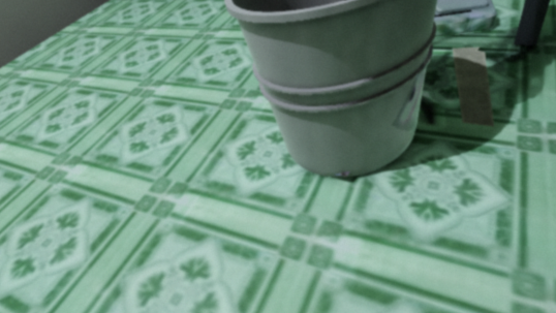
### What's the camera's distance to point (467, 124)?
25.9 in

### From this vantage point, how far off is point (502, 157)?
23.2 in

### How far off is point (452, 77) from point (113, 166)?
29.4 in

### From this vantage point, how far off is point (428, 111)?
27.7 in

